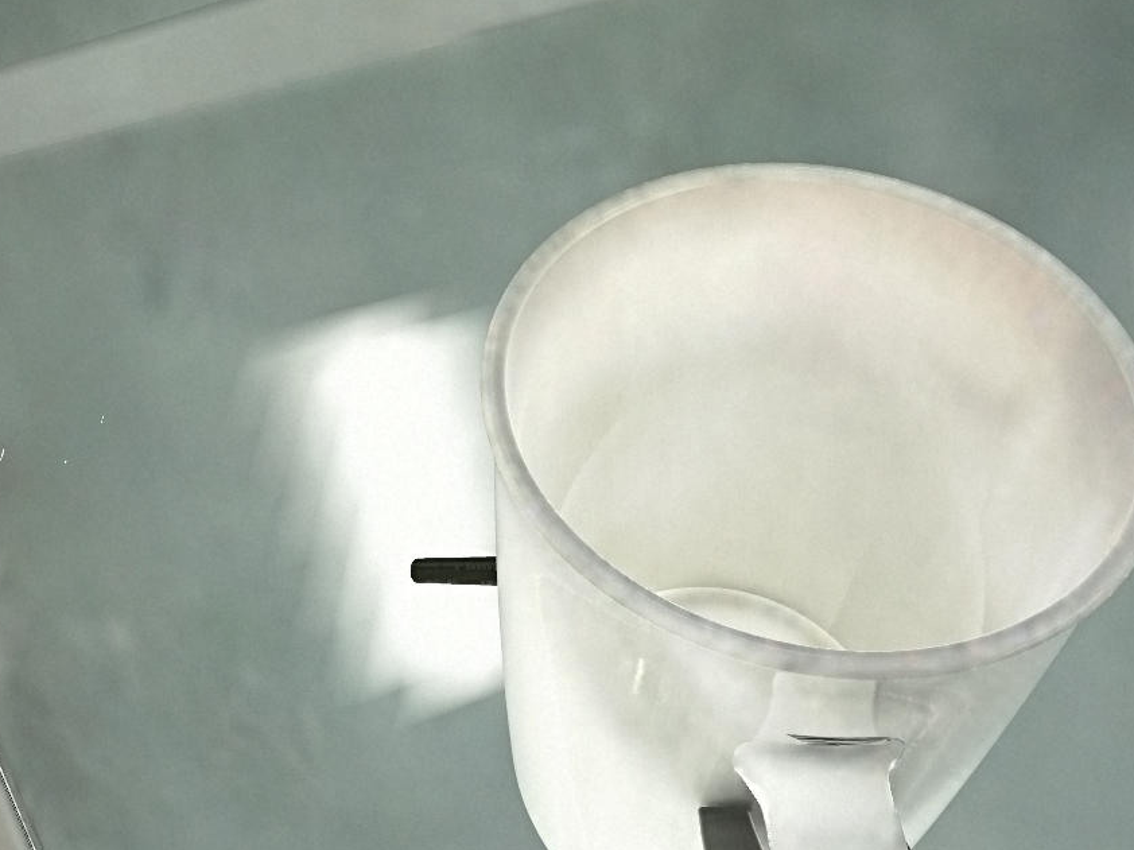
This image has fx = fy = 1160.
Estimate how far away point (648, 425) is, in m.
0.215
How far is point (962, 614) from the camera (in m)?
0.207
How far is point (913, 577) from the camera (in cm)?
22.2
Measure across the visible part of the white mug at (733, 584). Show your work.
Actual span ≈ 7.2 cm
Endpoints: (494, 481), (1018, 709)
Span in the image = √((1018 − 494)² + (709 − 481)²) = 571 px
